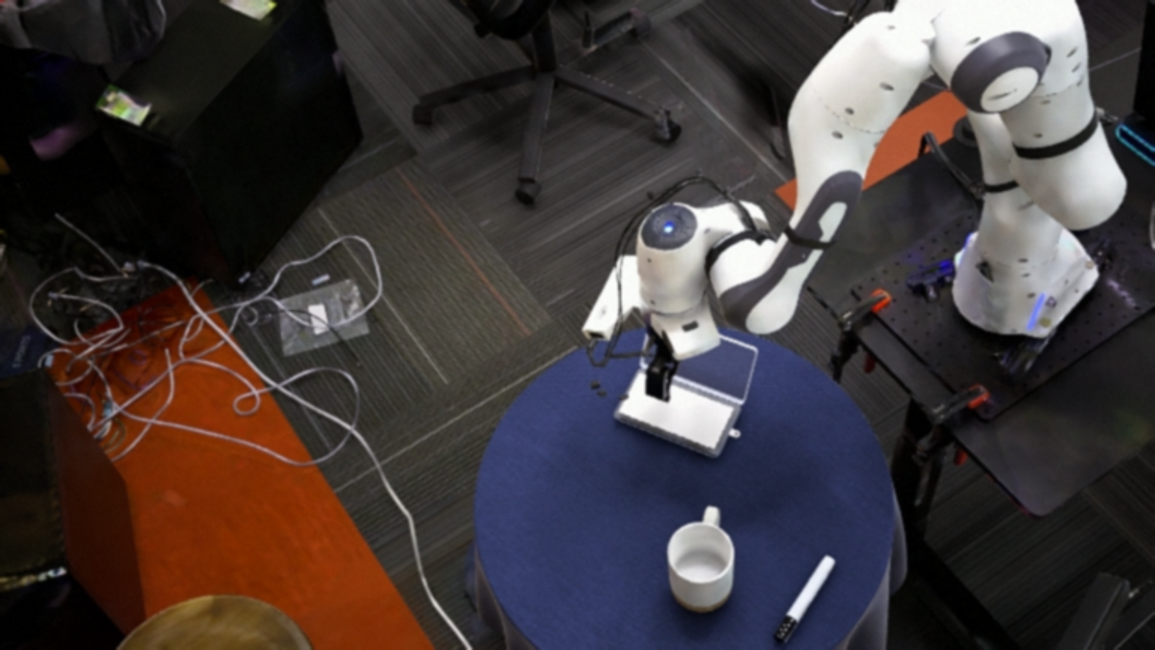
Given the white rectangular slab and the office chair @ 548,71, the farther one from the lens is the office chair.
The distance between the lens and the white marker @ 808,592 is 1.94 meters.
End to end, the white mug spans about 0.13 meters.
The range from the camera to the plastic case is 2.10 meters.
